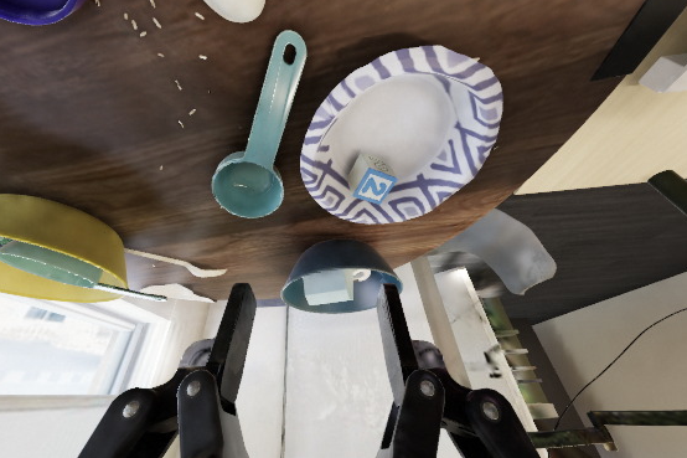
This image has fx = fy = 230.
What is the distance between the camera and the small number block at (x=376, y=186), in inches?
Approximately 8.0 inches
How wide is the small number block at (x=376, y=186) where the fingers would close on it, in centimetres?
Approximately 4.1 centimetres
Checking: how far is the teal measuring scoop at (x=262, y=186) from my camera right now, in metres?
Approximately 0.235 metres
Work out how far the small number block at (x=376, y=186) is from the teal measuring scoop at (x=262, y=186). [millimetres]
Approximately 115 millimetres
